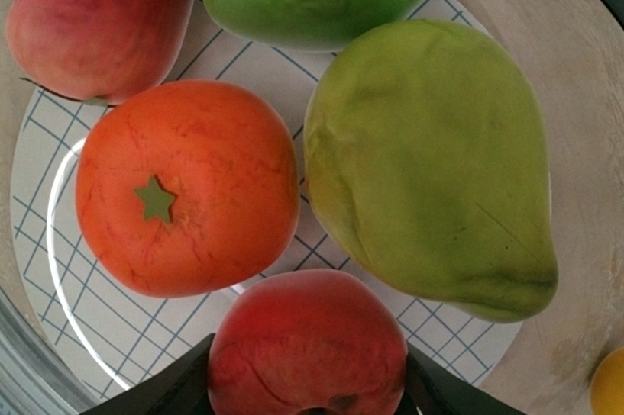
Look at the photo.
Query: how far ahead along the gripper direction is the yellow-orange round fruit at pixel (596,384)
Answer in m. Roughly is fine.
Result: Around 0.01 m.
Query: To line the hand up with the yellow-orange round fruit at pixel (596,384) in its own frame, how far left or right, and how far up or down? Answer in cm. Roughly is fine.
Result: Right by 25 cm, then down by 10 cm.
